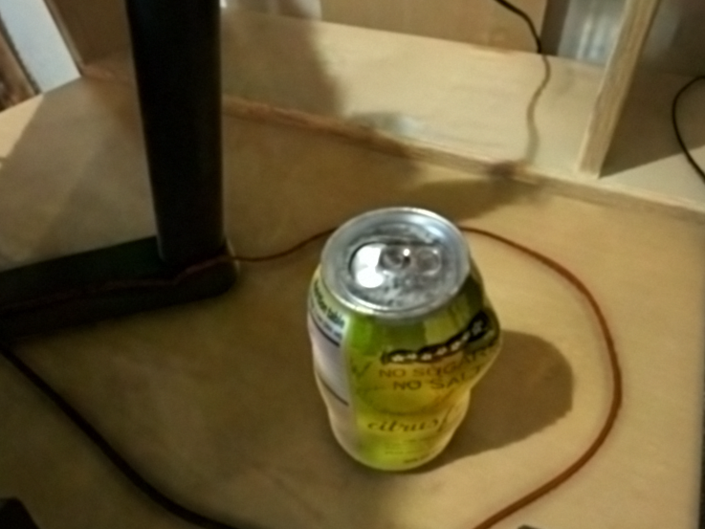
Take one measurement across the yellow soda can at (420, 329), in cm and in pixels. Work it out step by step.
Real size ≈ 7.6 cm
Edge pixels: (313, 365), (493, 306)
Apparent size = √((493 − 313)² + (365 − 306)²) = 189 px
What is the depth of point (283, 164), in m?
0.422
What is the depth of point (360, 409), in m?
0.183
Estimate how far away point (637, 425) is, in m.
0.240
